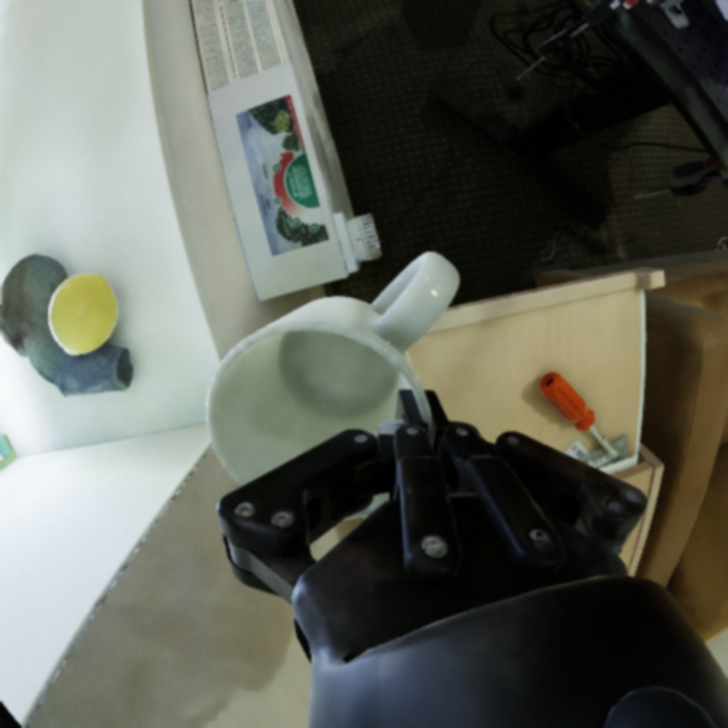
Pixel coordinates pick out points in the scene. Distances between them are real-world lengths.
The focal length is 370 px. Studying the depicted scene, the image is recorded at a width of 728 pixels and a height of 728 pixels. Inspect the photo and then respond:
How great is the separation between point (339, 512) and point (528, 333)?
1.059 feet

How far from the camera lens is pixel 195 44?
34.2 cm

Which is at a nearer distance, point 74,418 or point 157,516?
point 157,516

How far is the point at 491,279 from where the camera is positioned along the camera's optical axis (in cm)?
100.9

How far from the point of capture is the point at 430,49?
790 mm

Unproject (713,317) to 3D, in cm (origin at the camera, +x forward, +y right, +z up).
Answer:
(36.7, 50.9, 6.7)

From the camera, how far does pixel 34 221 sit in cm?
26.9

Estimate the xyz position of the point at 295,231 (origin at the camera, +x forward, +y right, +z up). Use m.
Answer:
(0.427, -0.084, 0.162)

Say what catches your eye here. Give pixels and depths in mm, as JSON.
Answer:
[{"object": "yellow lemon", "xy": [77, 326], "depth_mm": 240}, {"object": "screwdriver", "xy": [573, 405], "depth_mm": 360}]

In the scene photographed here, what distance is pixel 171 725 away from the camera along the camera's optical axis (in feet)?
0.400

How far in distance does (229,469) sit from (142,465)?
18.4 cm

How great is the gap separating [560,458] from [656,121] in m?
1.437

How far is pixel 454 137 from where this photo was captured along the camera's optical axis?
0.882 m

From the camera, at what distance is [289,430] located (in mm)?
206

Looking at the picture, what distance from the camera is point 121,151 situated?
9.80 inches

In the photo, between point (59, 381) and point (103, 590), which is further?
point (59, 381)

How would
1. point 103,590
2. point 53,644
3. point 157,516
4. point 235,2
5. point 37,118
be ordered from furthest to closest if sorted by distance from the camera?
point 235,2 → point 37,118 → point 157,516 → point 103,590 → point 53,644
